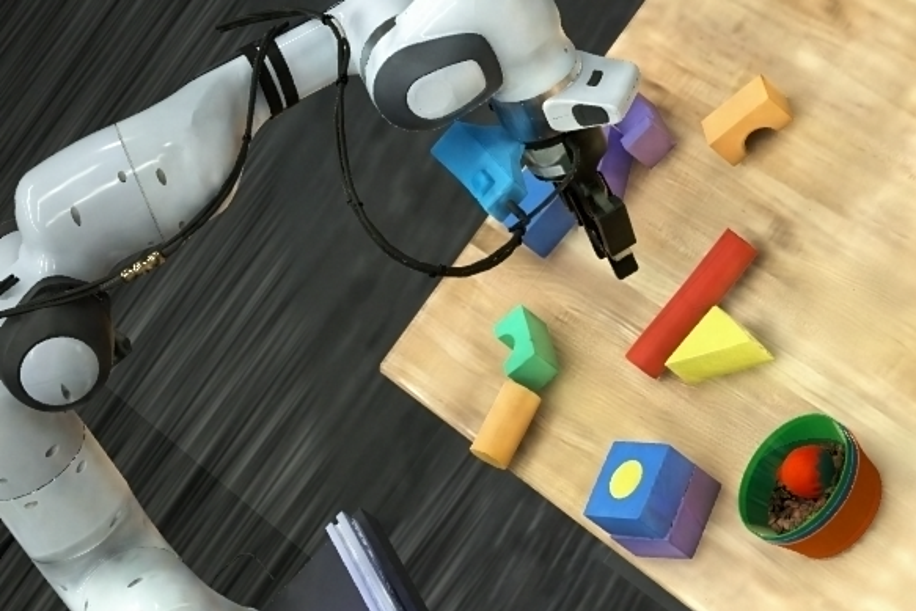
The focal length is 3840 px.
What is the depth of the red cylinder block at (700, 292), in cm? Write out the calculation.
Actual span ≈ 15.3 cm
Opposite edges: (639, 368), (743, 240)
Apparent span = sqrt((743 - 639)^2 + (368 - 240)^2) = 165 px
Depth = focal length * actual span / apparent span = 3840 * 15.3 / 165 = 356.1 cm
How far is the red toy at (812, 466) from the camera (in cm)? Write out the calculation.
Actual span ≈ 4.5 cm
Opposite edges: (792, 491), (826, 450)
Apparent span = sqrt((826 - 792)^2 + (491 - 450)^2) = 53 px
Depth = focal length * actual span / apparent span = 3840 * 4.5 / 53 = 326.0 cm
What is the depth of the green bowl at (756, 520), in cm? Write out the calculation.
Actual span ≈ 12.0 cm
Opposite edges: (756, 535), (833, 419)
Apparent span = sqrt((833 - 756)^2 + (535 - 419)^2) = 139 px
Depth = focal length * actual span / apparent span = 3840 * 12.0 / 139 = 331.5 cm
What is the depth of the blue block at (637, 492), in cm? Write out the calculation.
Actual span ≈ 9.4 cm
Opposite edges: (620, 535), (658, 443)
Apparent span = sqrt((658 - 620)^2 + (535 - 443)^2) = 100 px
Depth = focal length * actual span / apparent span = 3840 * 9.4 / 100 = 361.0 cm
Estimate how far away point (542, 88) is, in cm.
332.8
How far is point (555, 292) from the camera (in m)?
3.77
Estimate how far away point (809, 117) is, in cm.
363.0
